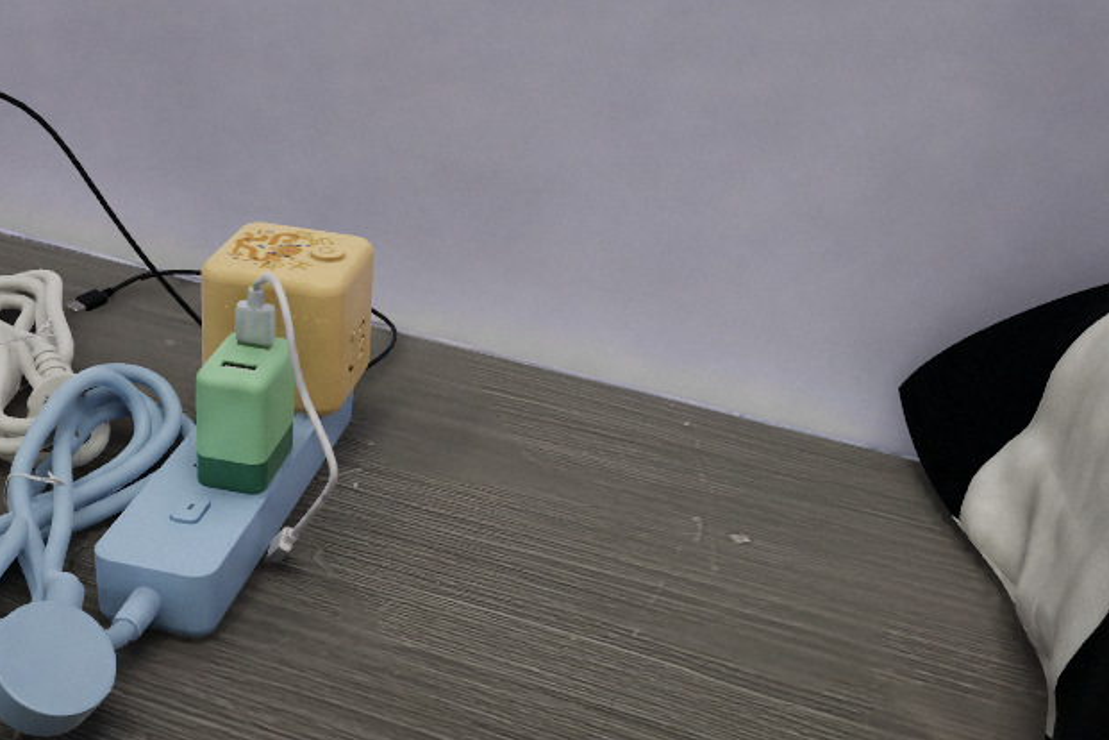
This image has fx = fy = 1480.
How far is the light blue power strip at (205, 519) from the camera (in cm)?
52.9
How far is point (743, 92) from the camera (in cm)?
65.6
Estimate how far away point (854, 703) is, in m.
0.49
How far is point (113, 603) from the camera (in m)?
0.50
